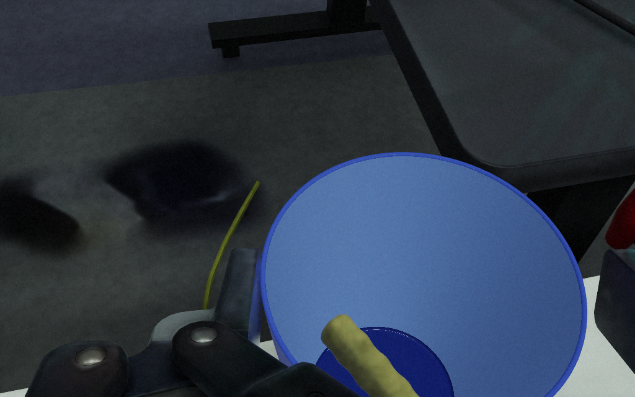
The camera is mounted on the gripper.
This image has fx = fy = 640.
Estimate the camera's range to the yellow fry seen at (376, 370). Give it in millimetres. About 201 millimetres from the camera.
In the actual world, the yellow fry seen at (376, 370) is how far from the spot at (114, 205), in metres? approx 1.102 metres
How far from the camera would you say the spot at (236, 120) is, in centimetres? Its depth is about 138.0 centimetres.
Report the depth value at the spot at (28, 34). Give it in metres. Depth: 1.522 metres.
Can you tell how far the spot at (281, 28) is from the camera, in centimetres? 144.9 centimetres from the camera.
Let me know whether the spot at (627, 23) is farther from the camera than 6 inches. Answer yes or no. Yes.
